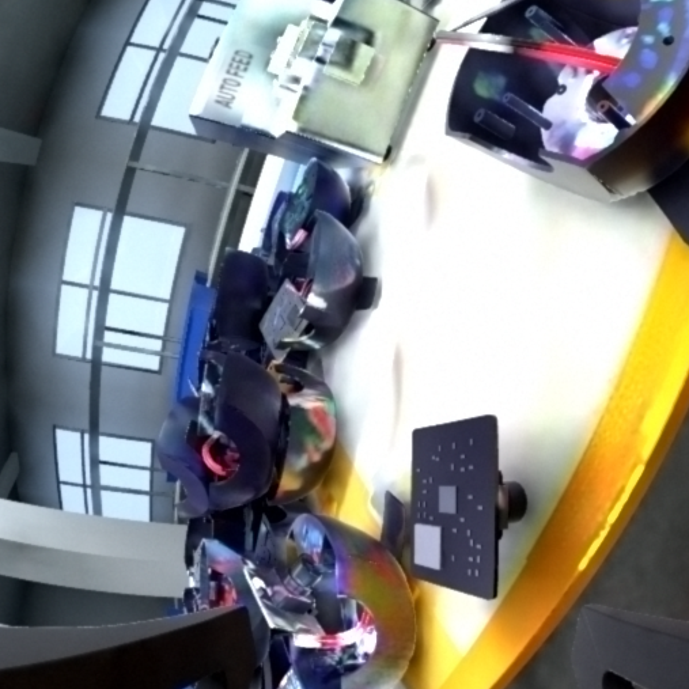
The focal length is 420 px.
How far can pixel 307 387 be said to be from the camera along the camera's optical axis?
0.279 metres

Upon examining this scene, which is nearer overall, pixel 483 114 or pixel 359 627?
pixel 483 114

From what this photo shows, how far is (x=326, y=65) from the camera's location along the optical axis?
231 millimetres

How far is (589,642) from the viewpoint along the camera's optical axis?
0.052m

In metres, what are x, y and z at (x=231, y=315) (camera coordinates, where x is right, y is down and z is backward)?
(-0.088, -0.023, -0.324)

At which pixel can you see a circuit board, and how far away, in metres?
(445, 487), 0.117 metres

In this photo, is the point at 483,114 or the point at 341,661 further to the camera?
the point at 341,661

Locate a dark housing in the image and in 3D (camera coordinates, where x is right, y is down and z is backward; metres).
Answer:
(329, 666), at (-0.015, 0.174, -0.184)

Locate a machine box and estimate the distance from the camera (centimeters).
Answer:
[306,86], 23.8 centimeters

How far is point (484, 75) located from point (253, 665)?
19.8 centimetres

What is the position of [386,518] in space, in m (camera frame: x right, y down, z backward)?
(0.019, 0.084, -0.193)

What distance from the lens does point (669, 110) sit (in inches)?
2.30

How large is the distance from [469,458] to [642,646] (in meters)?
0.076

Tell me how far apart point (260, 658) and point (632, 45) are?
1.092ft

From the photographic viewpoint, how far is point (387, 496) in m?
0.191

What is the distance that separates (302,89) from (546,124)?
0.567 feet

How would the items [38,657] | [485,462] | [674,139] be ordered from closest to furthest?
[38,657] → [674,139] → [485,462]

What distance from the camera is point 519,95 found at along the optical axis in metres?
0.138

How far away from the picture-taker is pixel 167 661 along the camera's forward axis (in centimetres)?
4.2

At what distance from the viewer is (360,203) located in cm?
30.6
